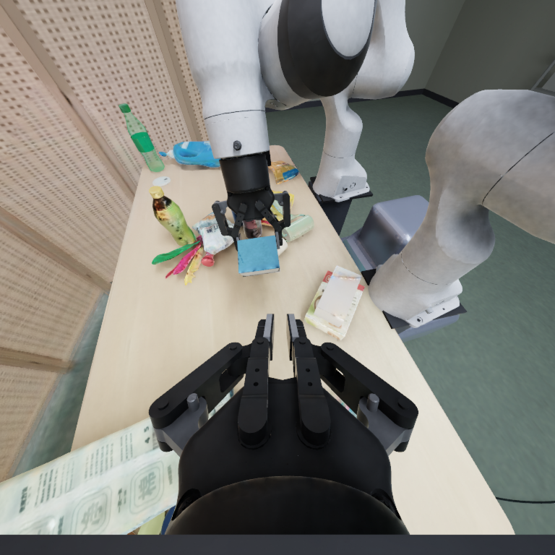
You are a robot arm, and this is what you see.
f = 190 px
In terms of distance to the camera, between the blue box near (251, 256) and the green lint roller near (295, 230) the larger belongs to the green lint roller.
The distance between the lens and the orange snack bag near (287, 171) is 807 mm.
In camera coordinates, the white box near (340, 290) has a depth of 431 mm.
Comparing the colourful feather shuttlecock near (199, 256) and the green soda bottle near (143, 143), the more distant object is the green soda bottle.
The distance from the camera to pixel (76, 34) is 677 mm.
Pixel (41, 327) has a depth from the camera of 988 mm.
